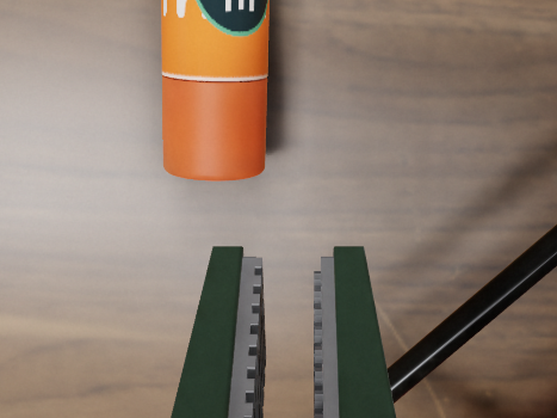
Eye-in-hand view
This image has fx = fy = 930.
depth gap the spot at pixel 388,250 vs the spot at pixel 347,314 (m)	0.141
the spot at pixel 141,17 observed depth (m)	0.254
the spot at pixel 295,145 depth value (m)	0.263
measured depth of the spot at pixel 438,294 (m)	0.274
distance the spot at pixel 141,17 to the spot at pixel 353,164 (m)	0.071
